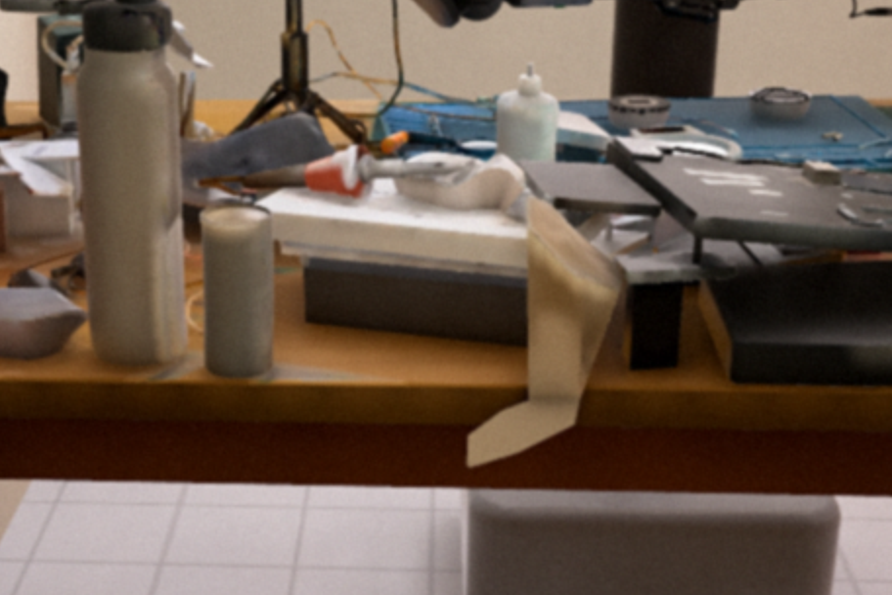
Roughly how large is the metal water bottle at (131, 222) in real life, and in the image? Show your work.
Real size ≈ 22.6 cm
Edges: (125, 51), (137, 365)
Size in pixels = √((137 − 125)² + (365 − 51)²) = 314 px
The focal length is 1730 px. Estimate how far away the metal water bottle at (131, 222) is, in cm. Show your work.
Depth = focal length × real size / size in pixels = 1730 × 22.6 / 314 = 124.5 cm
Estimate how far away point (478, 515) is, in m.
2.252
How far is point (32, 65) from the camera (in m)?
2.895
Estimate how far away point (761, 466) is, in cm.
129.3
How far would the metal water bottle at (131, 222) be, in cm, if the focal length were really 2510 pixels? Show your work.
Depth = focal length × real size / size in pixels = 2510 × 22.6 / 314 = 180.7 cm
